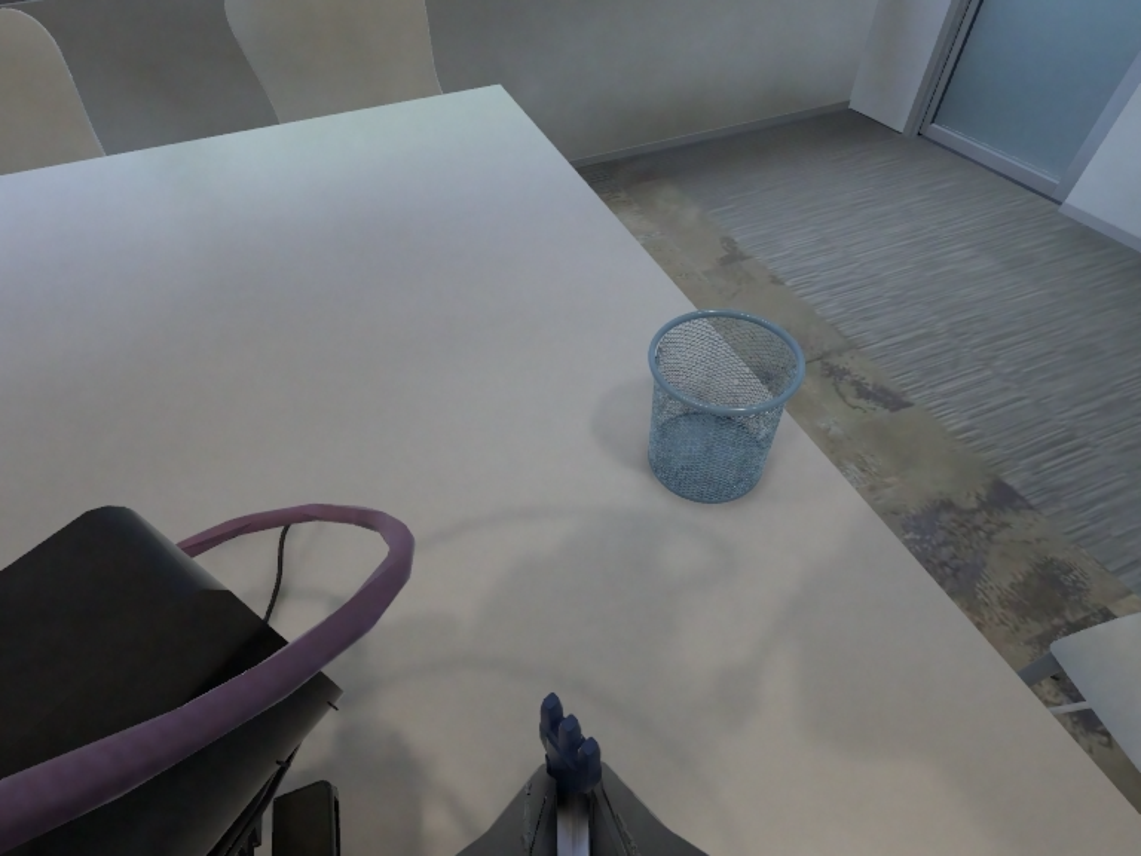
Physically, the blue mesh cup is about 12.6 centimetres in length.
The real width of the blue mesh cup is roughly 7.6 centimetres.
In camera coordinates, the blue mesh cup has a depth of 39.4 centimetres.
